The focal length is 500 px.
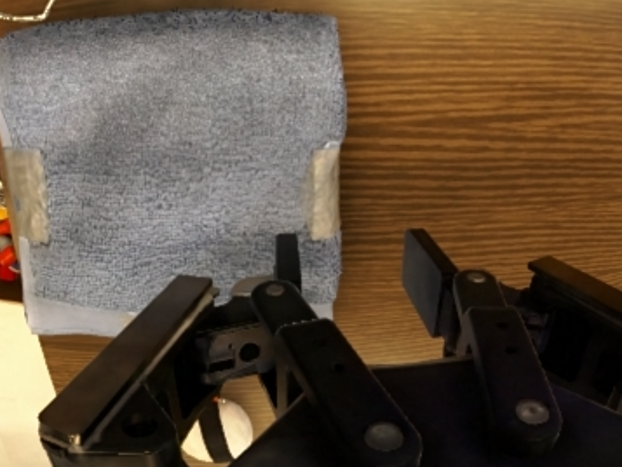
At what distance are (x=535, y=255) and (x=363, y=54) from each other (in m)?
0.156

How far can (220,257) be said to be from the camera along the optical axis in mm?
236

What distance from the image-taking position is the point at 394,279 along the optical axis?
0.273 m

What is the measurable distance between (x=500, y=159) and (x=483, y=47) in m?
0.060

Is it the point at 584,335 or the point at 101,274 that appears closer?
the point at 584,335

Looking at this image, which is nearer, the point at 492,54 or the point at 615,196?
the point at 492,54

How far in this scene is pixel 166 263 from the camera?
231 mm

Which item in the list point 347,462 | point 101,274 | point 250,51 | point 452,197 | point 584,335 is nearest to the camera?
point 347,462

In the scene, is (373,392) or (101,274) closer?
(373,392)

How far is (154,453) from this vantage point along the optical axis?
0.071 m

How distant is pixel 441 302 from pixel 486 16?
0.160 m

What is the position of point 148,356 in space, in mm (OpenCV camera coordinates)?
(-30, 24, 89)

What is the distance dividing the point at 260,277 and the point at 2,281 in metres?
1.007

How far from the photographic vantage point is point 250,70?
194 mm

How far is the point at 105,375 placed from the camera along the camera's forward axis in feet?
0.269

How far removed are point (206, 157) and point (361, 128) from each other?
0.079 meters

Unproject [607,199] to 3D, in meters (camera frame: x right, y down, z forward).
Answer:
(0.182, -0.016, 0.268)

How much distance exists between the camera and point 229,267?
23.8 centimetres

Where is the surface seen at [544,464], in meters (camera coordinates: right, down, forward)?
(0.038, 0.039, 0.070)

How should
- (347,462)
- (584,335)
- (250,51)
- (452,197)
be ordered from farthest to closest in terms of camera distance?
(452,197) > (250,51) > (584,335) > (347,462)

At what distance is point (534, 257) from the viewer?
0.277 m

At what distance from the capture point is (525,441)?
0.230 feet

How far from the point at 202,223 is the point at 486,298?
0.469 feet
